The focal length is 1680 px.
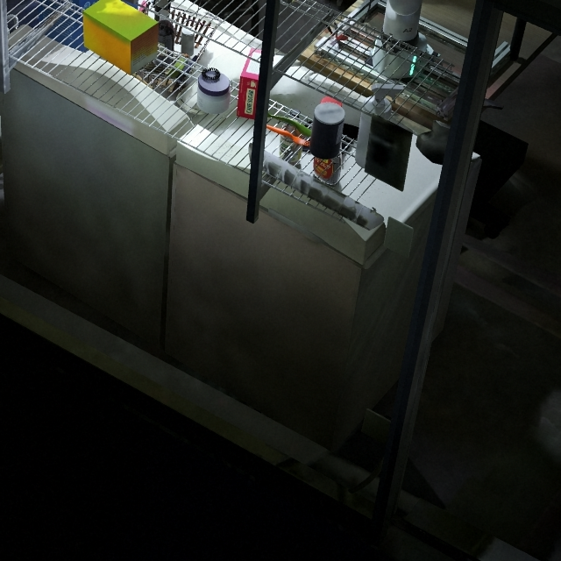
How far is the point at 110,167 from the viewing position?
205.44 inches

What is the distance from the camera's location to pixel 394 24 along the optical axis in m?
5.260

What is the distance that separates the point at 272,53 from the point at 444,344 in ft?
6.252

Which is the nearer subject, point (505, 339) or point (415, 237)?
point (415, 237)

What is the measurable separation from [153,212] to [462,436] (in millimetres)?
1264

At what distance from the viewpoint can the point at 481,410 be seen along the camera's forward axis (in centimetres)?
560.7

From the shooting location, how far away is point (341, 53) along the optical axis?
546.3 centimetres

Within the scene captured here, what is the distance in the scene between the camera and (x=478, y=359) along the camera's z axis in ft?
18.900

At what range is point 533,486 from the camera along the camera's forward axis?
540.7 cm

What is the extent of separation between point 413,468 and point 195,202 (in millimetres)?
1143

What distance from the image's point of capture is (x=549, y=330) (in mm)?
5884

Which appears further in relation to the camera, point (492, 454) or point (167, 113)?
point (492, 454)

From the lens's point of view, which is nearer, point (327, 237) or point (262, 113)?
point (262, 113)

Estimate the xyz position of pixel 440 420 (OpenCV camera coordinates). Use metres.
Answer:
(0.529, 0.462, 5.564)

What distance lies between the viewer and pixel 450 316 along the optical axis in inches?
231.78

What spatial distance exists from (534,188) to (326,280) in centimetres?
173.8

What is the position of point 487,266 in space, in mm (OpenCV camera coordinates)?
(748, -49, 6071)
